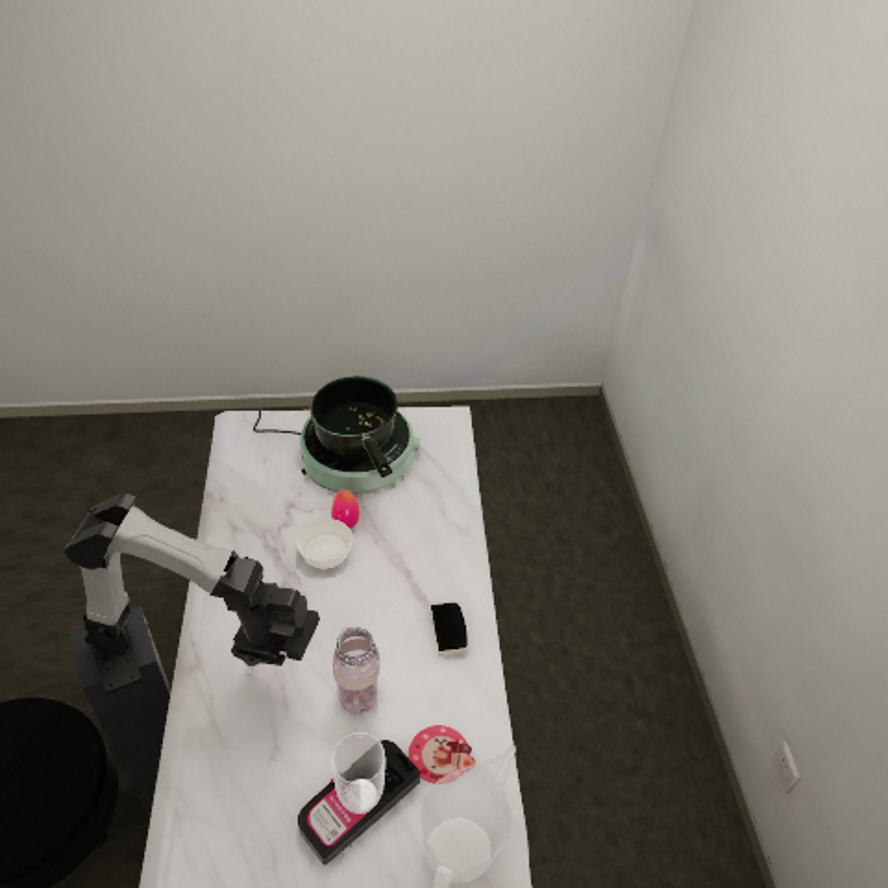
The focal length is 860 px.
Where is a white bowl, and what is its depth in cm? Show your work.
Position in the image: (322, 542)
Edge pixels: (296, 544), (351, 544)
Size in the image = 351 - 296 = 55 px
Physical size ~ 12.0 cm
Depth = focal length * physical size / size in the image = 860 * 12.0 / 55 = 187.6 cm
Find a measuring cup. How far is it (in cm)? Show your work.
Position in the image: (365, 752)
Edge pixels: (358, 732), (358, 813)
Size in the image = 813 - 732 = 81 px
Physical size ~ 14.2 cm
Depth = focal length * physical size / size in the image = 860 * 14.2 / 81 = 150.8 cm
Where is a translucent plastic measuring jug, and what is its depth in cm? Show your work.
Position in the image: (456, 822)
Edge pixels: (420, 814), (512, 818)
Size in the image = sqrt((512 - 420)**2 + (818 - 814)**2) = 92 px
Physical size ~ 15.5 cm
Depth = focal length * physical size / size in the image = 860 * 15.5 / 92 = 144.9 cm
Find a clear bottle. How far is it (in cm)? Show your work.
Position in the image: (357, 659)
Edge pixels: (333, 670), (378, 670)
Size in the image = 378 - 333 = 45 px
Physical size ~ 8.2 cm
Depth = focal length * physical size / size in the image = 860 * 8.2 / 45 = 156.7 cm
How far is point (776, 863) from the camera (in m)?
2.13
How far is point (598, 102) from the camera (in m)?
2.56
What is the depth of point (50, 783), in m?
2.01
